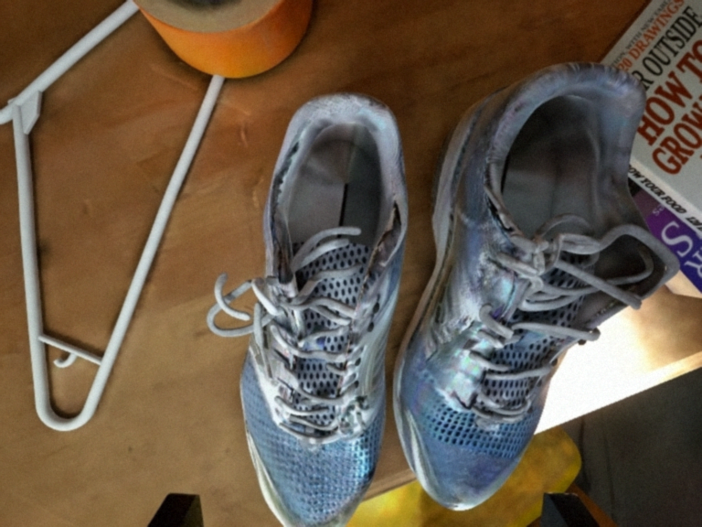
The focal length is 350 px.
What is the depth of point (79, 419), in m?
0.25
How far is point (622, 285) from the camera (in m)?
0.14
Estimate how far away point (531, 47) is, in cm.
26.6
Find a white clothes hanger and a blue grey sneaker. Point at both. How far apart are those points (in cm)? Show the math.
White clothes hanger: pixel (15, 110), depth ≈ 25.1 cm
Blue grey sneaker: pixel (356, 252), depth ≈ 16.6 cm
Offset across the image ≈ 26.7 cm
Depth offset = 25.1 - 16.6 = 8.5 cm
Distance = √(offset across the image² + depth offset²) = √(26.7² + 8.5²) = 28.0 cm
